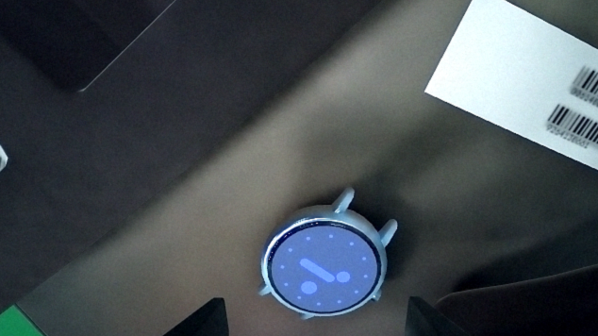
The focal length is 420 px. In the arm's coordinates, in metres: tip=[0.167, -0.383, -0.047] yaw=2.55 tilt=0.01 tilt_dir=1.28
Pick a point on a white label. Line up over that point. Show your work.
White label: pixel (589, 112)
Where the gripper would land: (317, 278)
Error right in the image ≈ 0.077 m
Error up in the image ≈ 0.050 m
Image right, in the arm's axes = (cos(yaw), sin(yaw)) = (cos(2.55), sin(2.55)) = (-0.830, 0.558)
Image up, in the arm's axes = (-sin(yaw), cos(yaw)) = (-0.558, -0.830)
Move = error right · image right + error up · image up = 0.077 · (-0.830, 0.558) + 0.050 · (-0.558, -0.830) = (-0.092, 0.001) m
Goal = tip + move = (0.167, -0.383) + (-0.092, 0.001) = (0.075, -0.382) m
Distance to move = √((-0.092)² + 0.001²) = 0.092 m
Lined up before moving (within 0.02 m)? 0.092 ≥ 0.02, so no
